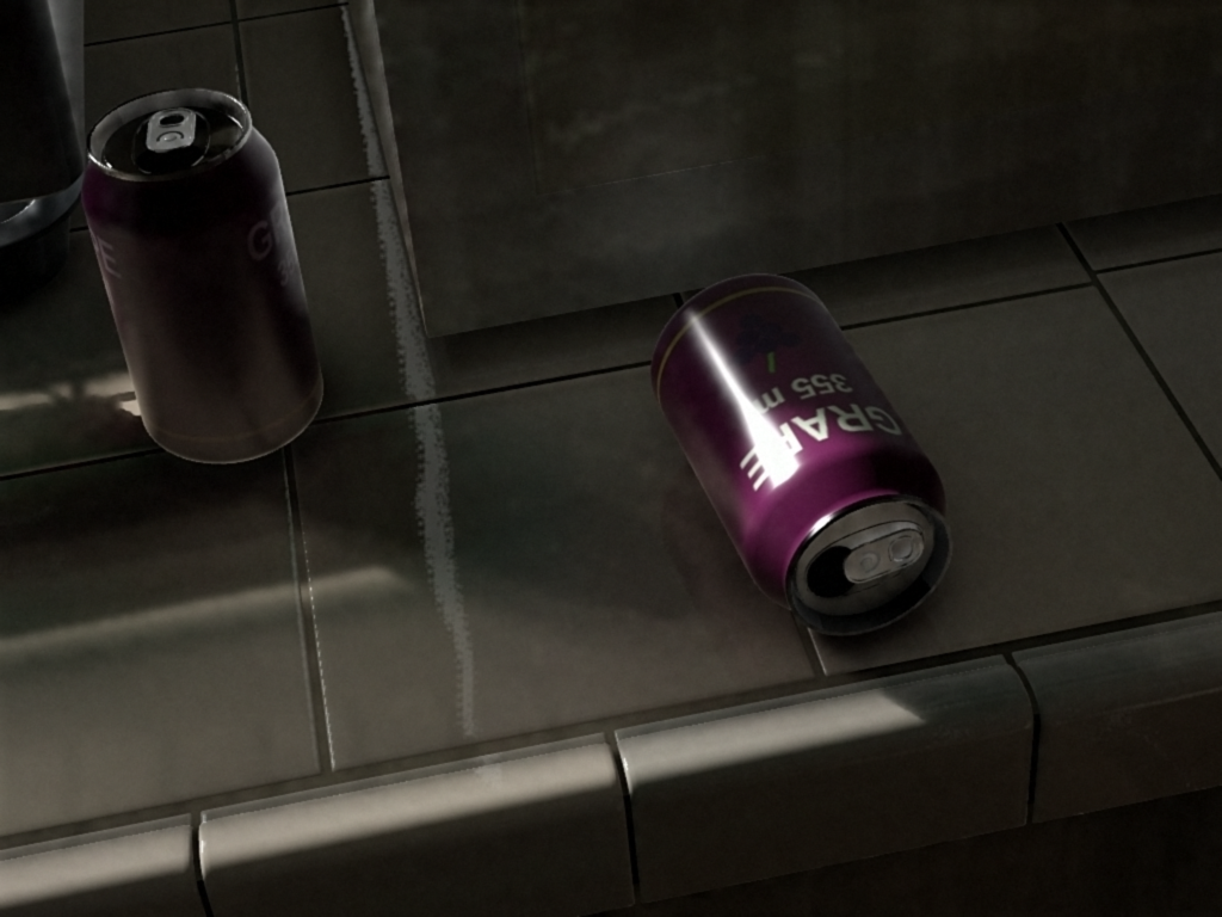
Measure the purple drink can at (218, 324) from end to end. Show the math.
Real size ~ 13.0 cm
Edges: (154, 91), (256, 458)
Apparent size = sqrt((256 - 154)**2 + (458 - 91)**2) = 381 px
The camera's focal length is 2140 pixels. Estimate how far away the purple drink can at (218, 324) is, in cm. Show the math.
Depth = focal length * real size / apparent size = 2140 * 13.0 / 381 = 73.0 cm
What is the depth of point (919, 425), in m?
0.748
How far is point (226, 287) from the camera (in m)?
0.706
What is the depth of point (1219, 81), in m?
0.777
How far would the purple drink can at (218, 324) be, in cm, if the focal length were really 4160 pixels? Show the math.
Depth = focal length * real size / apparent size = 4160 * 13.0 / 381 = 141.9 cm
